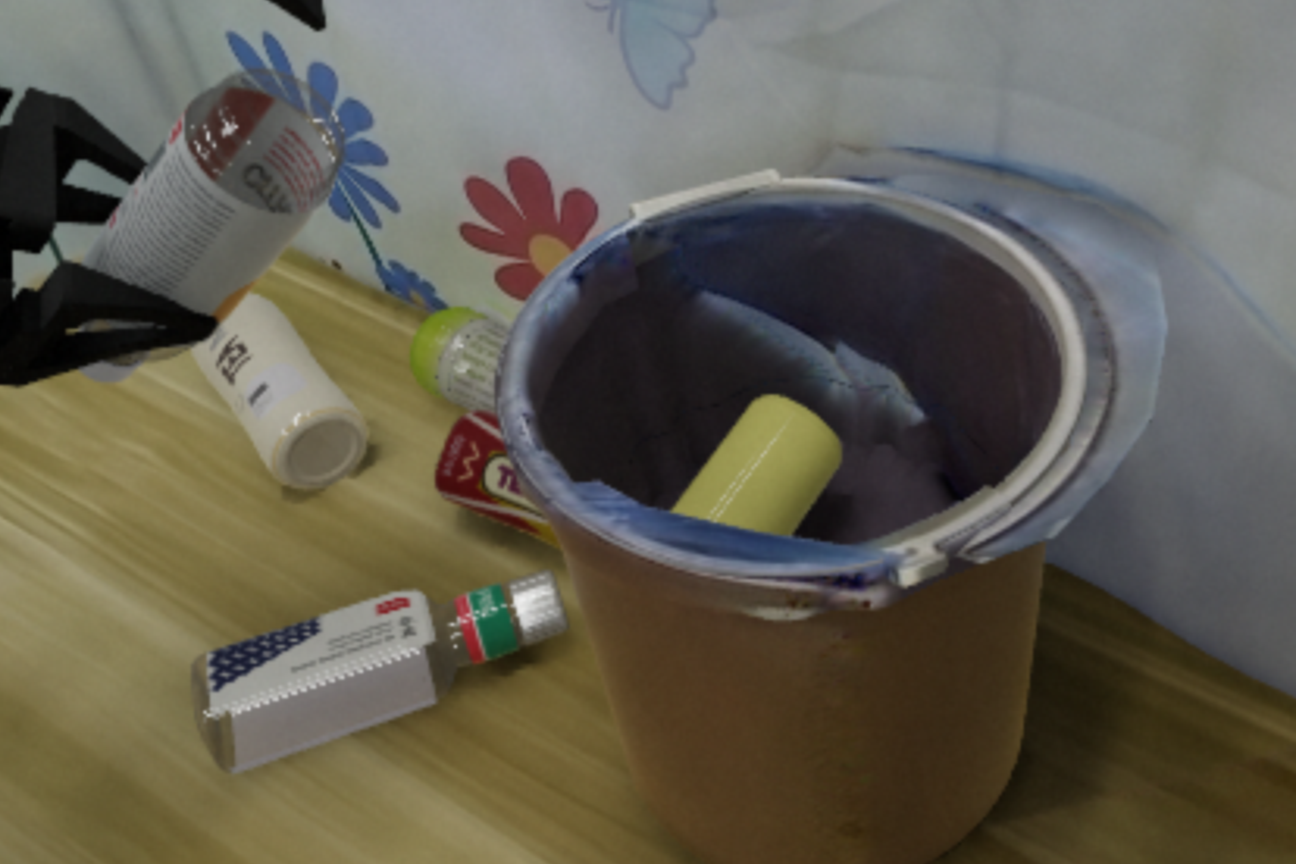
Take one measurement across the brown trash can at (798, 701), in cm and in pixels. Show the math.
True size ~ 21.1 cm
Edge pixels: (601, 677), (1023, 730)
Size in the image = sqrt((1023 - 601)**2 + (730 - 677)**2) = 425 px
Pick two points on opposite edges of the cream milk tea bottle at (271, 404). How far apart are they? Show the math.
True size ~ 6.2 cm
Edge pixels: (244, 426), (321, 366)
Size in the image = sqrt((321 - 244)**2 + (426 - 366)**2) = 98 px
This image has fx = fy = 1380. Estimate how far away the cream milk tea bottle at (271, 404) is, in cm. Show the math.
Distance = focal length * true size / size in the image = 1380 * 6.2 / 98 = 87.3 cm
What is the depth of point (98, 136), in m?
0.578
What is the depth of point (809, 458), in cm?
69.5
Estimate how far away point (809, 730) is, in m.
0.586
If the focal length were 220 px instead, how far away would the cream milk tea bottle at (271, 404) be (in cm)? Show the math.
Distance = focal length * true size / size in the image = 220 * 6.2 / 98 = 13.9 cm
